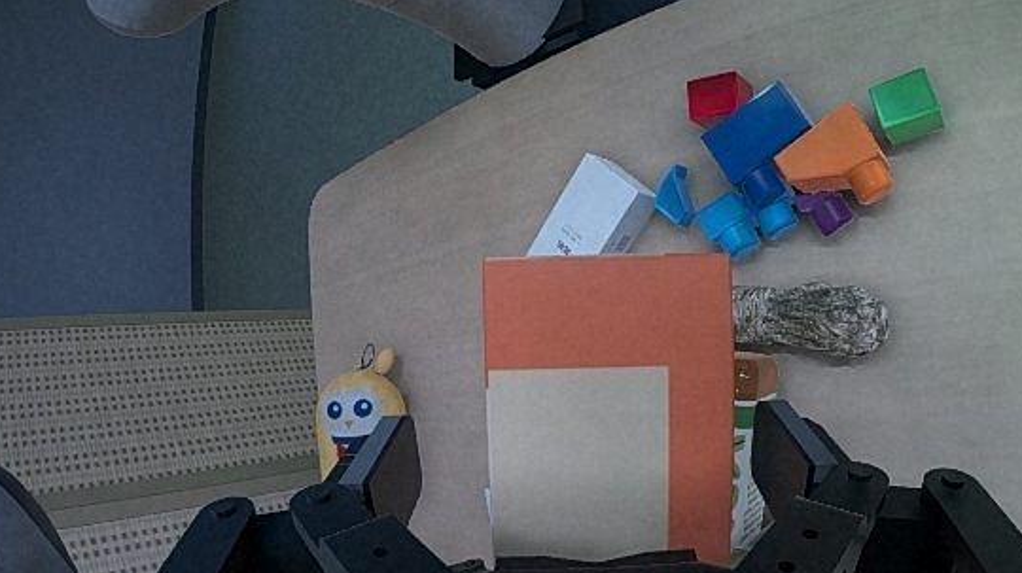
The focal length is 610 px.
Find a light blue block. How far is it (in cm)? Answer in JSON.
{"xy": [723, 216], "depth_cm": 38.4}
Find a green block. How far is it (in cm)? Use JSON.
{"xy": [915, 99], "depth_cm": 28.6}
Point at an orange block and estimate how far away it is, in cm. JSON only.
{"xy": [829, 154], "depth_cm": 32.5}
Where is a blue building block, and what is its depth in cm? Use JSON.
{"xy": [771, 118], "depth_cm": 34.7}
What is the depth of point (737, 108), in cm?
36.9
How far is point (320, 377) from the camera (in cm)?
81.1
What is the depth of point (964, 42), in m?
0.288
